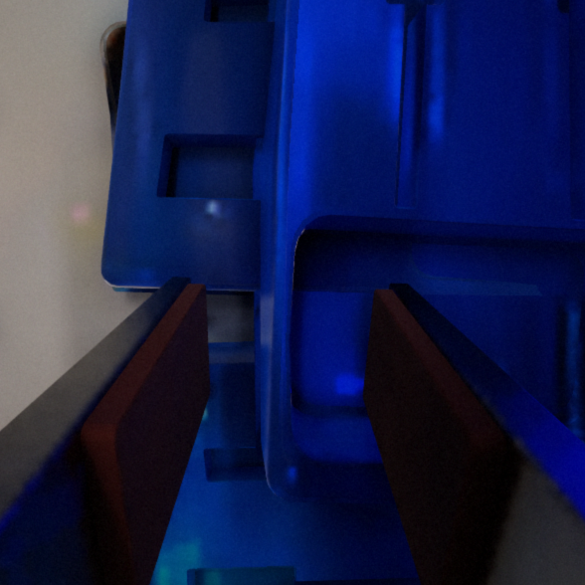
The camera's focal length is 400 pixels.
range to the spot at (187, 455) (metres) ... 0.061
depth reading for the spot at (461, 79) (metres) ... 0.078
dist the spot at (450, 213) to the spot at (461, 79) (metres) ... 0.026
the spot at (506, 294) compared to the spot at (450, 213), nearer ... spot at (450, 213)
distant one of the spot at (342, 133), the spot at (324, 525) ... spot at (324, 525)
the spot at (139, 0) observed depth (metres) ... 0.095
estimated 3D distance, the spot at (139, 0) to the spot at (187, 455) (metres) ... 0.101
distance between the spot at (342, 133) and the spot at (506, 294) (metres) ... 0.060
